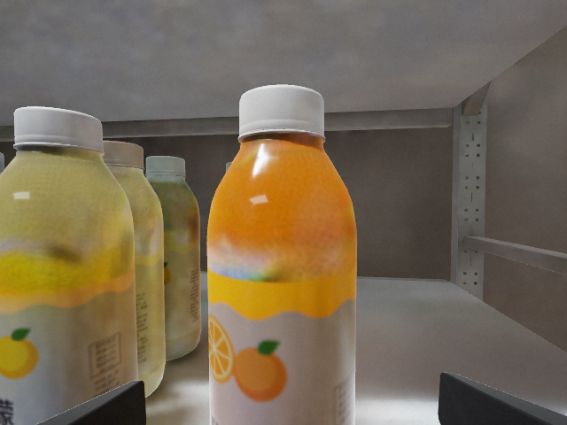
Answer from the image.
What about the orange juice bottle located at x=277, y=235, within 0.76in of the jaw tips? Answer yes or no. Answer: No.
Q: how far are the fingertips from point x=309, y=37? Answer: 13.8in.
Am I closer to point x=248, y=390 or to point x=455, y=47? Answer: Point x=248, y=390.
